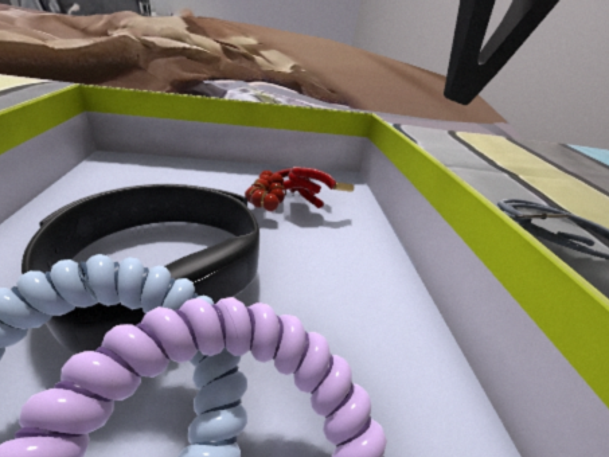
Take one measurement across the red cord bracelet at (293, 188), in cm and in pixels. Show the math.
True span: about 4.4 cm
Endpoints: (245, 192), (349, 184)
Span in pixels = sqrt((349 - 245)^2 + (192 - 184)^2) = 104 px
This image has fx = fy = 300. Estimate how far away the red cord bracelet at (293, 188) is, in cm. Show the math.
Depth = focal length * true span / span in pixels = 300 * 4.4 / 104 = 12.7 cm
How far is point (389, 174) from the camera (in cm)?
13.6
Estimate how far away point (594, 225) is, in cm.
14.6
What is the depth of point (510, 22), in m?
0.116
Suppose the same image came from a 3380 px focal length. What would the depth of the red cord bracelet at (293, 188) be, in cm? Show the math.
Depth = focal length * true span / span in pixels = 3380 * 4.4 / 104 = 143.0 cm
